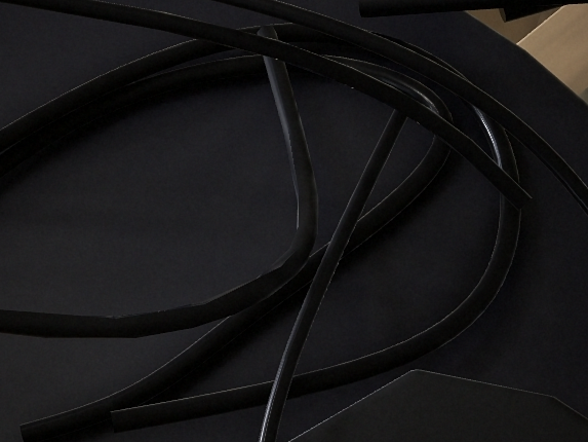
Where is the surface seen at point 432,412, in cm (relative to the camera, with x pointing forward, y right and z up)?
(75.6, 4.9, -6.7)

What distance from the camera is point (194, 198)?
849 mm

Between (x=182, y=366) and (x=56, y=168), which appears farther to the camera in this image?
(x=56, y=168)

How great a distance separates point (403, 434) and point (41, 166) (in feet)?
0.676

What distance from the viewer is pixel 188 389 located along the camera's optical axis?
2.619 ft

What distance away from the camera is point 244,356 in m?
0.804

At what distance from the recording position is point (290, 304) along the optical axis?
81.5 cm

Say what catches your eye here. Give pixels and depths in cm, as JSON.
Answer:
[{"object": "cord", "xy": [352, 217], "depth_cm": 77.5}]

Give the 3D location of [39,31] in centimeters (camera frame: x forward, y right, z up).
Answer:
(90.9, -10.8, 8.0)

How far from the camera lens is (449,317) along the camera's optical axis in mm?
783

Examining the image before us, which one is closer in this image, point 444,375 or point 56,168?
point 444,375

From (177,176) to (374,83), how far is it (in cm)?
12.4

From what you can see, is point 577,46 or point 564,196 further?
point 577,46

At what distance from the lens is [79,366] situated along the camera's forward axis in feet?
2.655

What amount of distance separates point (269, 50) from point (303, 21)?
0.078ft

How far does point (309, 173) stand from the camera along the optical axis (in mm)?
806

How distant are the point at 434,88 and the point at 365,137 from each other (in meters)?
0.036

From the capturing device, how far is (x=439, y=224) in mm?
829
